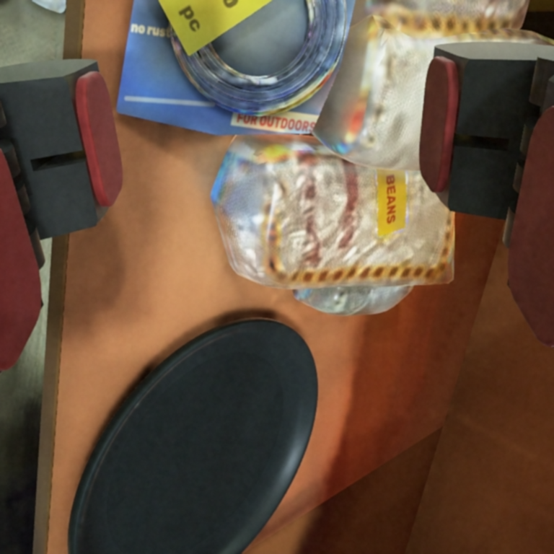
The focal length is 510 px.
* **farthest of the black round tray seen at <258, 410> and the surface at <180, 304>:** The black round tray seen at <258, 410>.
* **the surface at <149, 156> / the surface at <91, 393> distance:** 15.9 cm.
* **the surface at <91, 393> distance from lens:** 33.7 cm.
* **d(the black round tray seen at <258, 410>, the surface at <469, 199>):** 37.9 cm.
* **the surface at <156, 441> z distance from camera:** 39.0 cm.
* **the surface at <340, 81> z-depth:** 30.6 cm.
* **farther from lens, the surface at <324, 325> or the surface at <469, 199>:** The surface at <324, 325>.
